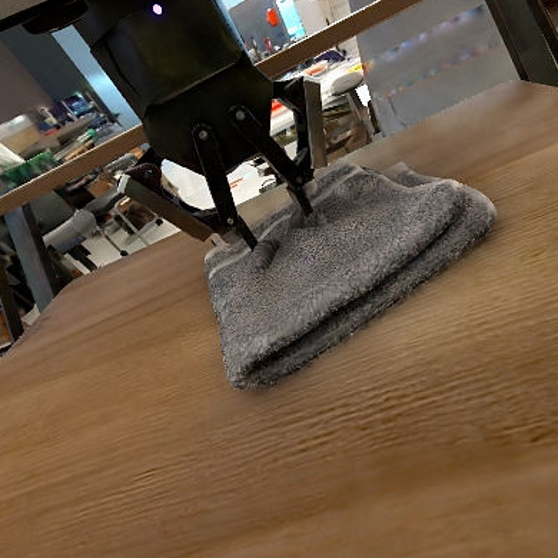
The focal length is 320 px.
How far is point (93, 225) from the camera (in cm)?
177.9
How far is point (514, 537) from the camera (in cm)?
9.6
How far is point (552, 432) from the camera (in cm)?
11.1
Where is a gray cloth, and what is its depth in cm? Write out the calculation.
Position in the image: (292, 302)
Opposite edges: (218, 325), (456, 181)
Apparent size = √((456 − 218)² + (325 − 181)²) = 278 px
Actual size ≈ 16.5 cm
Distance from the camera = focal length × actual size ÷ apparent size = 320 × 16.5 ÷ 278 = 19.0 cm
